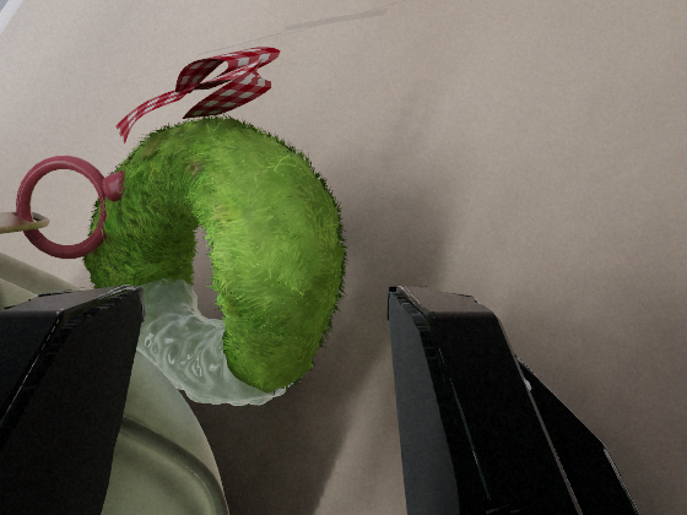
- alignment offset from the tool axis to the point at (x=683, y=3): 8 cm to the right / 4 cm up
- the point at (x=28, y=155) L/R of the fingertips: Left
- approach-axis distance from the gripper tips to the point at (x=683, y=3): 5 cm
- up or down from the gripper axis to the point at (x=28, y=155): Down
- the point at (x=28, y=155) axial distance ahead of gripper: 29 cm
